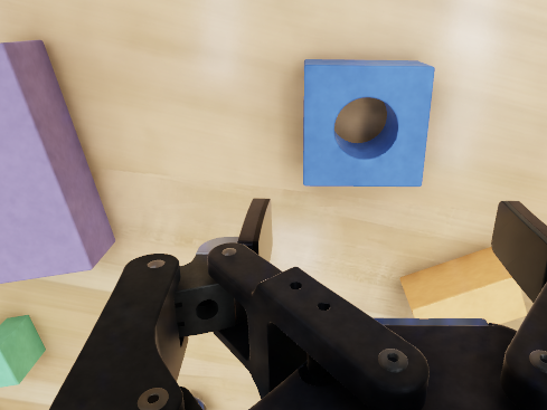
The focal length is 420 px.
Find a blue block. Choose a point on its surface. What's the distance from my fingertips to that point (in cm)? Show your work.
Where the fingertips would meet: at (378, 207), depth ≈ 17.3 cm
Blue block: at (409, 130), depth ≈ 24.9 cm
Ahead = object depth - fingertip depth = 24.9 - 17.3 = 7.6 cm
Right of the fingertips ≈ 3.1 cm
Down from the fingertips ≈ -3.9 cm
Total distance = √(ahead² + right² + down²) = √(7.6² + 3.1² + (-3.9)²) = 9.1 cm
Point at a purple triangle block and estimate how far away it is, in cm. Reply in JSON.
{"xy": [59, 205], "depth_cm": 25.9}
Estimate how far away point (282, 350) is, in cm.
9.7
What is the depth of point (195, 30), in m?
0.26
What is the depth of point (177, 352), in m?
0.10
